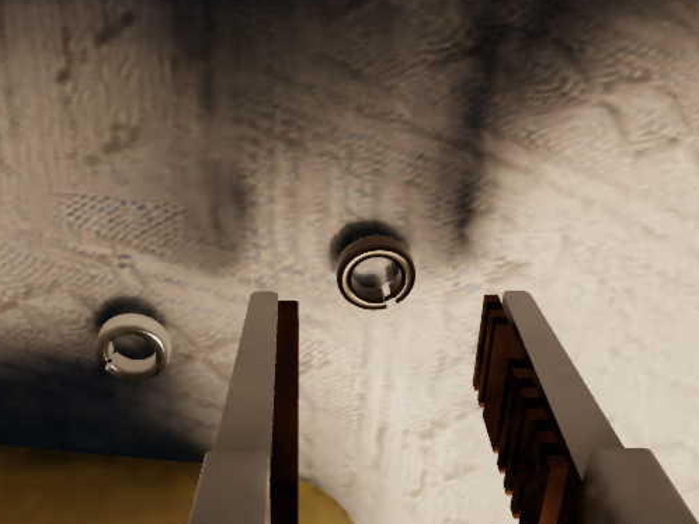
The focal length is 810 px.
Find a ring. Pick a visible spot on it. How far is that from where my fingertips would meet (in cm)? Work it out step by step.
Where the fingertips would meet: at (387, 338), depth ~ 12.2 cm
Ring: at (362, 250), depth ~ 13.1 cm
Forward = object depth - fingertip depth = 13.1 - 12.2 = 0.9 cm
Right of the fingertips ~ -0.3 cm
Down from the fingertips ~ -1.4 cm
Total distance = sqrt(forward**2 + right**2 + down**2) = sqrt(0.9**2 + (-0.3)**2 + (-1.4)**2) = 1.7 cm
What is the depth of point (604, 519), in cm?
7.9
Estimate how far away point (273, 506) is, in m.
0.087
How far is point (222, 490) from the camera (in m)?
0.078
